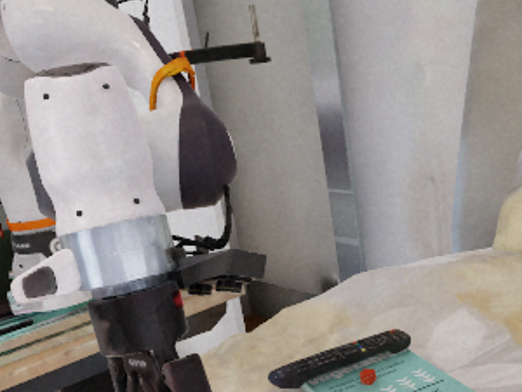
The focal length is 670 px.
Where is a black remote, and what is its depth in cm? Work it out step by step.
Pixel: (357, 349)
Edge pixels: (271, 383), (408, 335)
Apparent size = √((408 - 271)² + (383 - 335)²) = 145 px
Actual size ≈ 21.2 cm
Depth = focal length × actual size / apparent size = 670 × 21.2 / 145 = 98.0 cm
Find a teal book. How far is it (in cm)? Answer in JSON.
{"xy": [416, 391], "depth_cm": 86.3}
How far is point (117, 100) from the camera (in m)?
0.52
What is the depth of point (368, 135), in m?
2.28
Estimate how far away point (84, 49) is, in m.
0.70
